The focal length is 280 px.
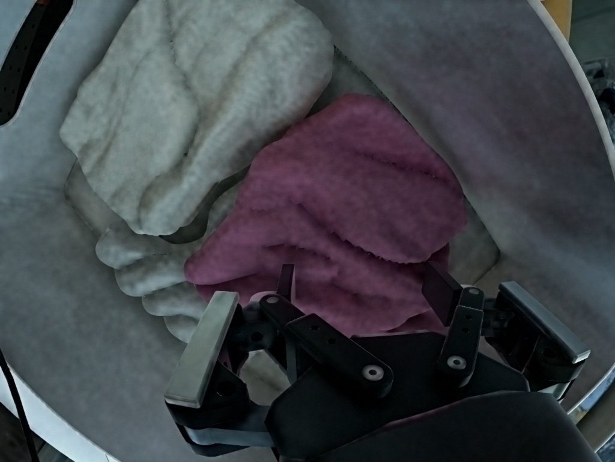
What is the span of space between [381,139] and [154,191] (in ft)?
0.442

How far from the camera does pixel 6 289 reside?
11.8 cm

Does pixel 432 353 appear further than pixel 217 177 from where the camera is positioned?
No

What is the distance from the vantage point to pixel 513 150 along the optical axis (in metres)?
0.102

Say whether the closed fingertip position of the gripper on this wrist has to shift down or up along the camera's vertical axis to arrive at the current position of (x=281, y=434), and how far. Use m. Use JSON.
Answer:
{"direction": "down", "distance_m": 0.026}

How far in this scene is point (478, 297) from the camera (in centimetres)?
10.8

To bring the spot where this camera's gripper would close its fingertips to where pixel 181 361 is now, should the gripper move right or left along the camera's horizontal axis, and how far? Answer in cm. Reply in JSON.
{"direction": "left", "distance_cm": 6.9}

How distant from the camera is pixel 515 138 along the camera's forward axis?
9.4 cm

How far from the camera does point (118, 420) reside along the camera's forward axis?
13.2cm

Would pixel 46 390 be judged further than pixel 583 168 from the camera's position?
Yes

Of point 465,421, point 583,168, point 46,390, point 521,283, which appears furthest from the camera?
point 521,283

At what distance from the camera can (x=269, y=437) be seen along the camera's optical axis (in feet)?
0.207

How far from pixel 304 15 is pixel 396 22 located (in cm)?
4.6

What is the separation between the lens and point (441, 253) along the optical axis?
178 mm

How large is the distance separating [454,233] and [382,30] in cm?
13.1

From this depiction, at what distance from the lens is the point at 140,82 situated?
4.91 inches

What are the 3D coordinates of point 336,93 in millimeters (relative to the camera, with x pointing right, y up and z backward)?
(21, 101, -190)

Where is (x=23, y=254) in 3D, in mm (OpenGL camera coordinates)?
(-228, -19, -145)

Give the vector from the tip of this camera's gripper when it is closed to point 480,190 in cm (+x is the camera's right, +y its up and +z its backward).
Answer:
(8.9, 5.3, 0.0)

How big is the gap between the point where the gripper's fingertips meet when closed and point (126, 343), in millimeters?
190

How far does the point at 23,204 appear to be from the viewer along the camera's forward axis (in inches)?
6.31

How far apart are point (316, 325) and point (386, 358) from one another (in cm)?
2.6

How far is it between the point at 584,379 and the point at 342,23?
263 mm

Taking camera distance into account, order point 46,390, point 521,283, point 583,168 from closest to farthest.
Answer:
point 583,168 → point 46,390 → point 521,283

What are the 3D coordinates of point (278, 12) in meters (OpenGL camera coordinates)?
(-0.015, 0.110, -0.113)

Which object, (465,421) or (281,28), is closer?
(465,421)

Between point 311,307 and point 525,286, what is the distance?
0.584 feet
